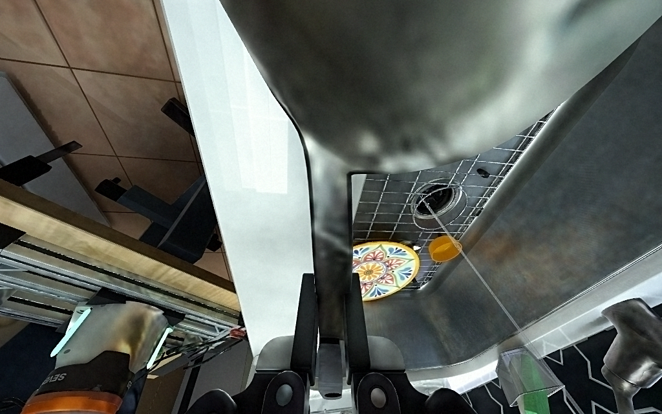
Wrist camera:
Input: Lateral offset direction of the sink grid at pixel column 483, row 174 relative to the TCP: left or right?
Output: right
Input: What forward advance puts the fingertips level with the sink grid?
Output: 30.8 cm
